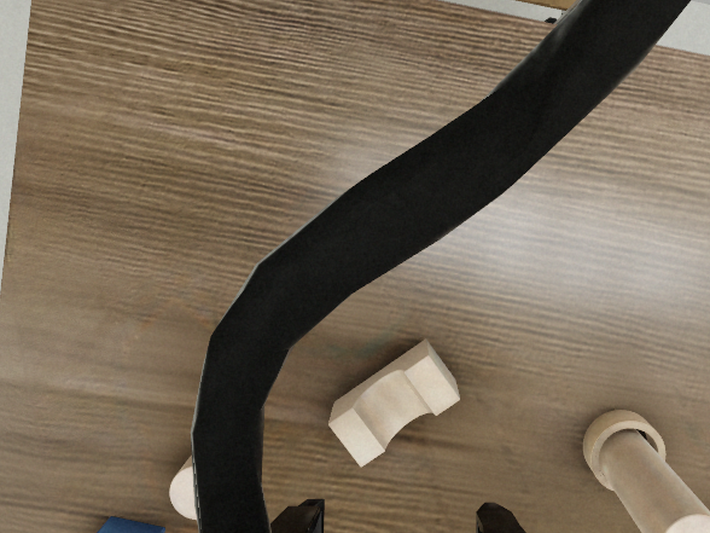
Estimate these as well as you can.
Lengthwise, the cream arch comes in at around 2.5 inches.
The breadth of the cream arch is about 1.2 inches.
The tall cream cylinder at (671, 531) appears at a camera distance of 9.1 inches.
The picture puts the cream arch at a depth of 11.1 inches.
